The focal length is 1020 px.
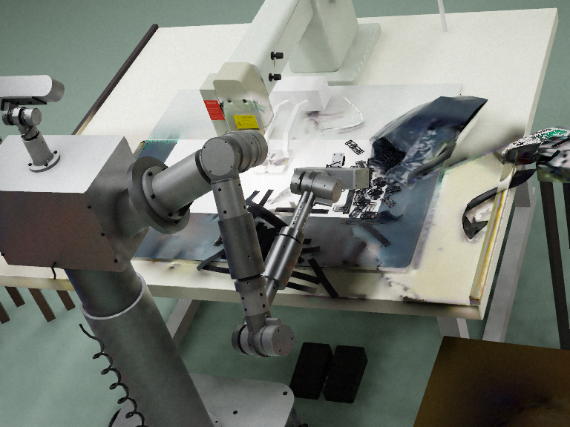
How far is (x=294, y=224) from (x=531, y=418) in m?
0.650

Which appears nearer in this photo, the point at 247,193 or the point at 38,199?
the point at 38,199

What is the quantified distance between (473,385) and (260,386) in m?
0.690

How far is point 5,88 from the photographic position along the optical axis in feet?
6.579

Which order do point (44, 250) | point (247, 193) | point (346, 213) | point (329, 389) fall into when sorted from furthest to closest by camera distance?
point (329, 389) > point (247, 193) > point (346, 213) > point (44, 250)

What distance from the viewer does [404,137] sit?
2.572m

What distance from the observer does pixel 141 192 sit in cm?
199.7

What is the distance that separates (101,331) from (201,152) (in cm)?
59.0

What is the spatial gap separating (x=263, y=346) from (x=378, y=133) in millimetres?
962

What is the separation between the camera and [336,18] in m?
2.942

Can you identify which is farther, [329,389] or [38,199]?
[329,389]

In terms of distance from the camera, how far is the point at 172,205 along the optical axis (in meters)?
2.014

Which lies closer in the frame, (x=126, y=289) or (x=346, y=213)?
(x=126, y=289)

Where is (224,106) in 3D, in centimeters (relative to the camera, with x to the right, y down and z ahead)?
(-15.2, -26.9, 256.9)

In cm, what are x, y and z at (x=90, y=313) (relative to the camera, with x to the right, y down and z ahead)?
(-43.3, 22.2, 227.9)

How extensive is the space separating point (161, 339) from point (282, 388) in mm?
480

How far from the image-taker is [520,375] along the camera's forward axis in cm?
224.0

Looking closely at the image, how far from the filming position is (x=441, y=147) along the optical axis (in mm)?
2533

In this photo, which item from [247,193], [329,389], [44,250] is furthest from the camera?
[329,389]

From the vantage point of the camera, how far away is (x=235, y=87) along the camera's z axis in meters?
2.513

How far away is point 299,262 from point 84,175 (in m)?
0.625

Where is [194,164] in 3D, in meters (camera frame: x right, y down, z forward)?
(-0.173, -0.094, 1.961)

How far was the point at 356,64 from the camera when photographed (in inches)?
117.09
